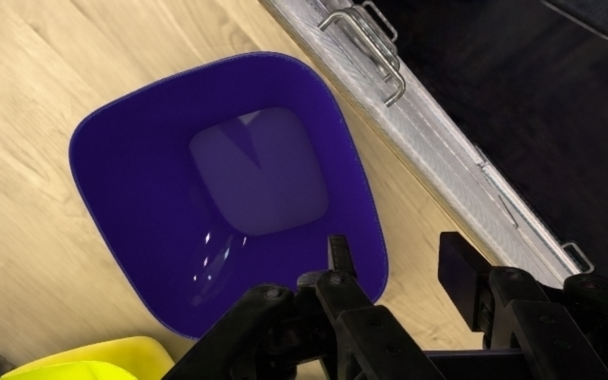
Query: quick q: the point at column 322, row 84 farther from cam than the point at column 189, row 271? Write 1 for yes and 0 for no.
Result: 0
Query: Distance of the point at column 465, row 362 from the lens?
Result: Roughly 3.6 in.
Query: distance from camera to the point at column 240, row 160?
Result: The point at column 240, row 160 sits about 13.9 in away.
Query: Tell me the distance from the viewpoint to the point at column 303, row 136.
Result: Roughly 13.2 in from the viewpoint.
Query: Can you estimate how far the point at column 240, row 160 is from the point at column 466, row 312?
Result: Around 9.8 in.
